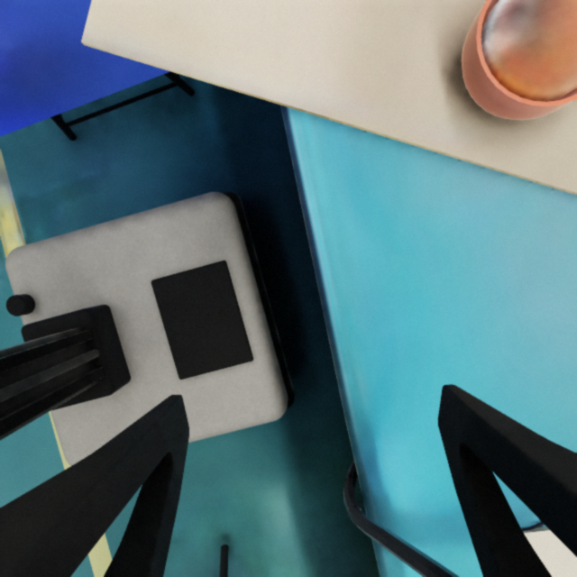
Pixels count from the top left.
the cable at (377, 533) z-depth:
7.2 inches
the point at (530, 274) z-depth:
8.1 inches
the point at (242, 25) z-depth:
7.9 inches
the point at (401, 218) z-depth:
8.1 inches
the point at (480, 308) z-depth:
8.2 inches
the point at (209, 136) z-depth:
37.2 inches
